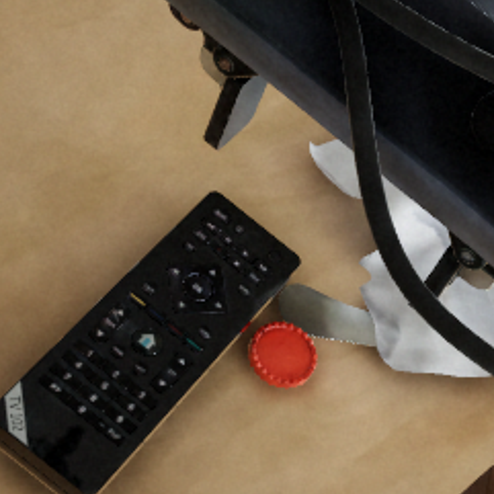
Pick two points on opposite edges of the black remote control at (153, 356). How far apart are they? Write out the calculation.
Physical span ≈ 5.4 cm
Endpoints: (96, 305), (190, 389)
Span in pixels = √((190 - 96)² + (389 - 305)²) = 126 px
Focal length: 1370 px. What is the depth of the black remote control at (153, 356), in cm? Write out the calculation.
Depth = focal length · physical span / span in pixels = 1370 · 5.4 / 126 = 58.7 cm
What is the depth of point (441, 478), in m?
0.642
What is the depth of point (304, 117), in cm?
71.7
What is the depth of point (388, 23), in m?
0.283
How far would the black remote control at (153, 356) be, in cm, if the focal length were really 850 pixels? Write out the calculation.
Depth = focal length · physical span / span in pixels = 850 · 5.4 / 126 = 36.4 cm
